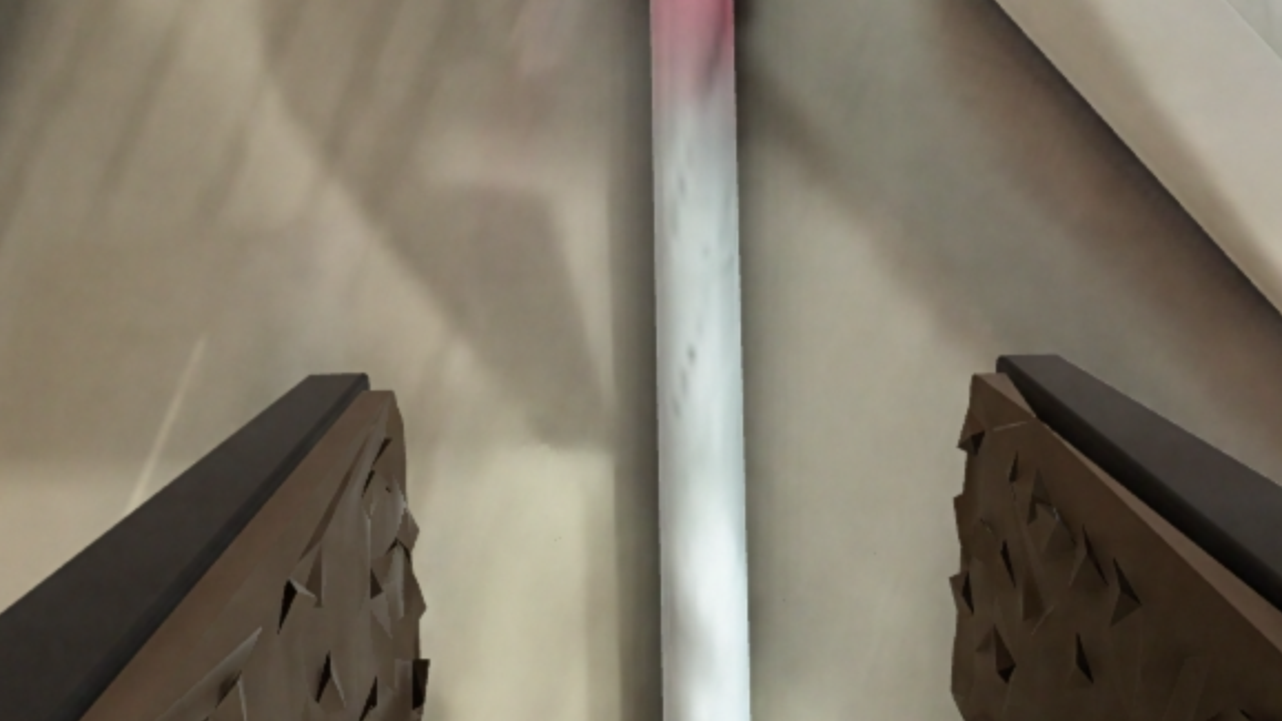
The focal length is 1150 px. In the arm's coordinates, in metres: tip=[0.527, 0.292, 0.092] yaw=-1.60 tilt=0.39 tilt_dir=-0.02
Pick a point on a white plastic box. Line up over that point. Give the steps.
White plastic box: pixel (1196, 27)
Going straight down, the gripper lands at: (676, 538)
Error right in the image ≈ 0.046 m
Error up in the image ≈ 0.042 m
Image right, in the arm's axes = (cos(yaw), sin(yaw)) = (cos(-1.60), sin(-1.60)) = (-0.029, -1.000)
Image up, in the arm's axes = (-sin(yaw), cos(yaw)) = (1.000, -0.029)
Move = error right × image right + error up × image up = 0.046 × (-0.029, -1.000) + 0.042 × (1.000, -0.029) = (0.041, -0.047) m
Goal = tip + move = (0.527, 0.292) + (0.041, -0.047) = (0.568, 0.245) m
Distance to move = √(0.041² + (-0.047)²) = 0.062 m
Lined up before the move (within 0.02 m)? 0.062 ≥ 0.02, so no
